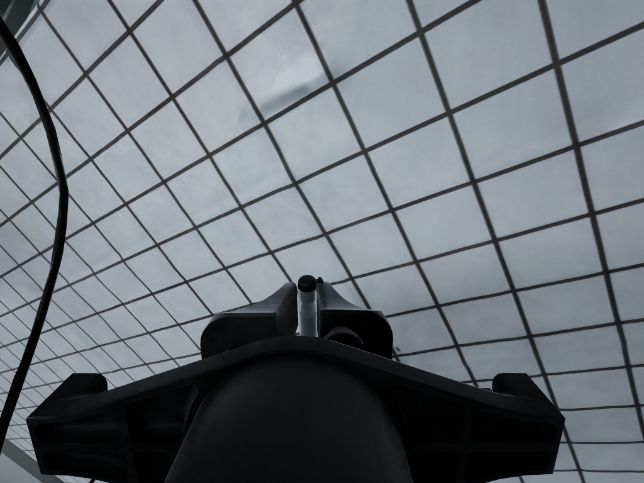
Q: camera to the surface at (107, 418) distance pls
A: 0.098 metres
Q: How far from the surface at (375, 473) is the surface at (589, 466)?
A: 0.328 metres
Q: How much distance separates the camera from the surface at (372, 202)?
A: 0.211 metres
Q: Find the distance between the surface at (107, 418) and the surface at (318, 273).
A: 0.166 metres
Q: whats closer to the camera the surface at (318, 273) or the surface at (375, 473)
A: the surface at (375, 473)
